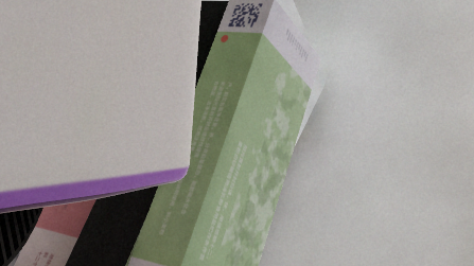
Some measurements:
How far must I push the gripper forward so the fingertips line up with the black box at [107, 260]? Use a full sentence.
The axial distance from the jaws to the black box at [107, 260] is 141 mm.
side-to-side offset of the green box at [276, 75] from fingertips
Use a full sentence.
With respect to the gripper tips, the lateral displacement of the green box at [276, 75] is 41 mm to the right.
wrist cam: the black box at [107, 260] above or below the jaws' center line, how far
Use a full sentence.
In the gripper's frame, the black box at [107, 260] sits relative to its pointing line, up or down, at 95 mm down.
